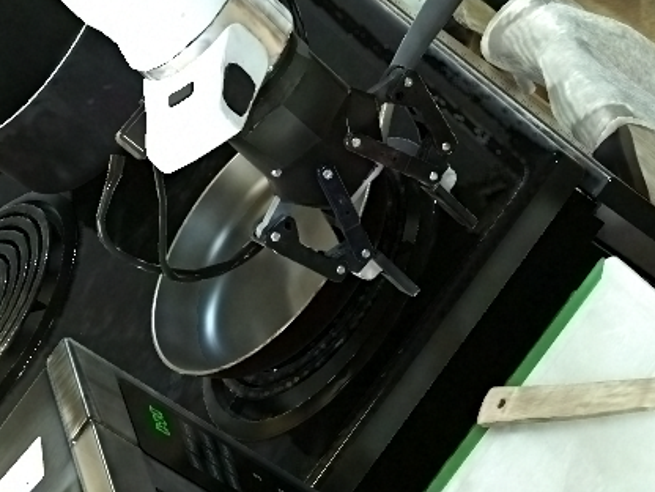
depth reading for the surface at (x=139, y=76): 2.87 m
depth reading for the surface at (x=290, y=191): 2.28 m
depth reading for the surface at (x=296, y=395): 2.62 m
